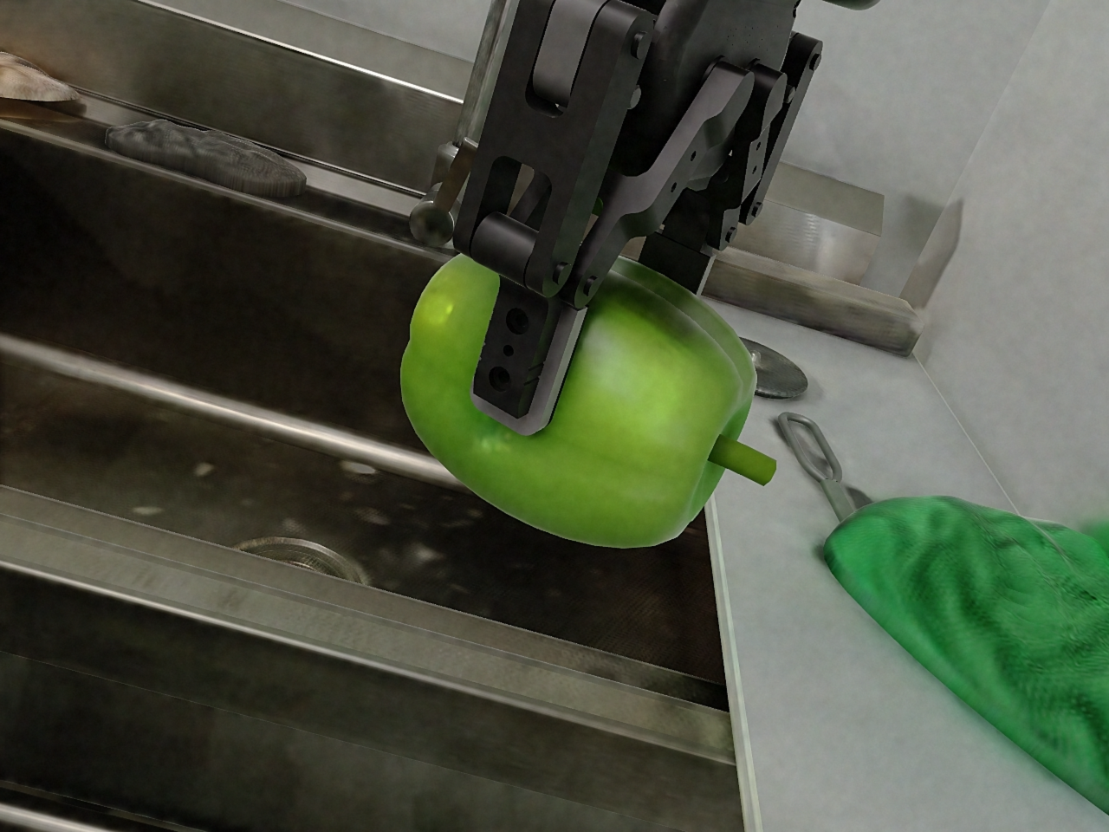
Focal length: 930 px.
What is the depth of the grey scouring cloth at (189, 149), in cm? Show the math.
Real span ≈ 16.3 cm
Opposite edges: (114, 126), (305, 185)
Span in pixels = √((305 - 114)² + (185 - 126)²) = 200 px
Distance = focal length × real span / span in pixels = 930 × 16.3 / 200 = 75.8 cm
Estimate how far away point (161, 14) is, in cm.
81.1
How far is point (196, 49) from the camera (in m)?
0.821
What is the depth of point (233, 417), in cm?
86.9
